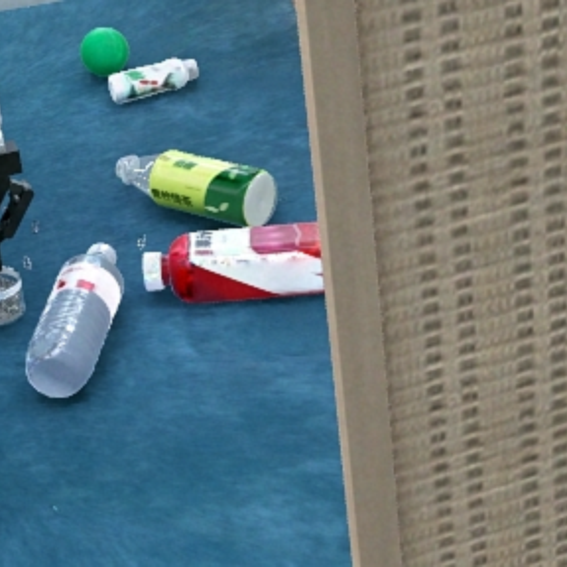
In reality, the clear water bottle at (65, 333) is 7 cm wide.
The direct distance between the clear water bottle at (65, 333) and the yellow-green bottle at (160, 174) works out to 34 cm.
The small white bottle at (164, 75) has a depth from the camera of 248 cm.
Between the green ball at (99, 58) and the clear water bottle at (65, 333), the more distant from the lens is the green ball.
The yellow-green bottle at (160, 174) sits 221 cm from the camera.
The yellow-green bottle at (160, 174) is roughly 6 cm across.
